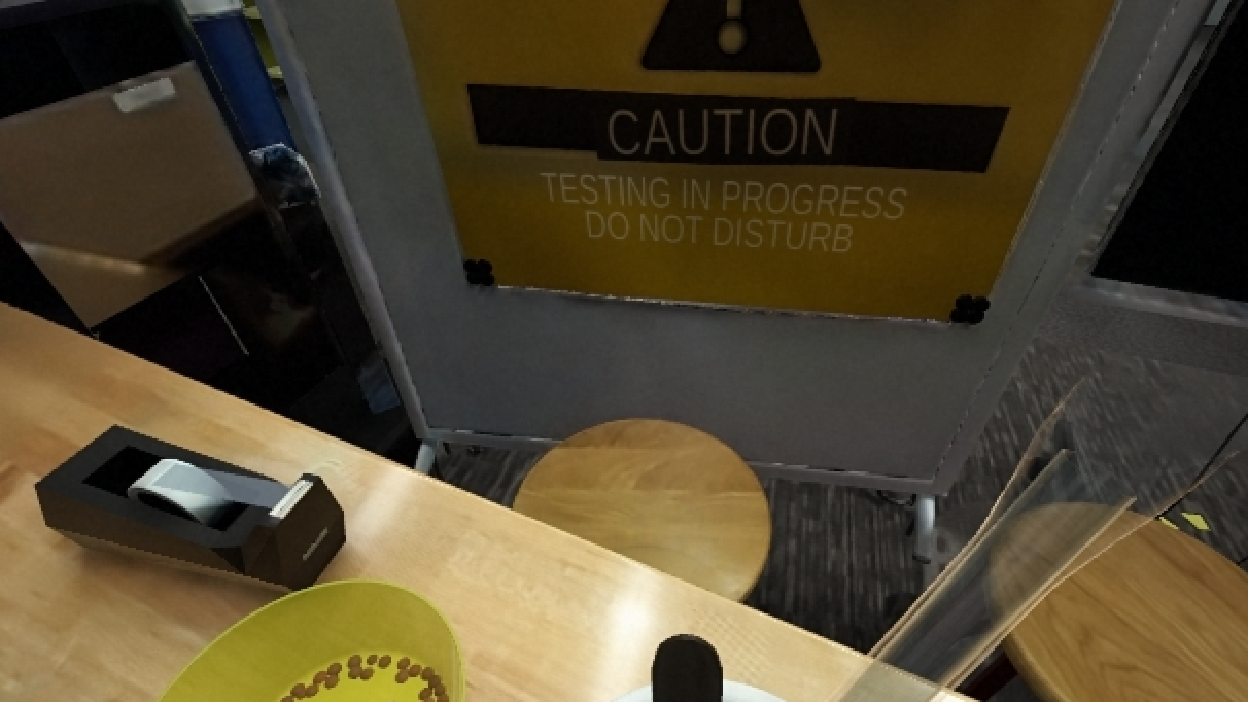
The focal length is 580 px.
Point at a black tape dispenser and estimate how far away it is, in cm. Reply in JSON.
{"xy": [188, 495], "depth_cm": 28.9}
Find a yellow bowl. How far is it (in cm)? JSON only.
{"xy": [239, 684], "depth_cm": 25.0}
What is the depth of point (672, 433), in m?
0.827
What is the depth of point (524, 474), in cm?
159.3
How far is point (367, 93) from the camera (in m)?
0.863
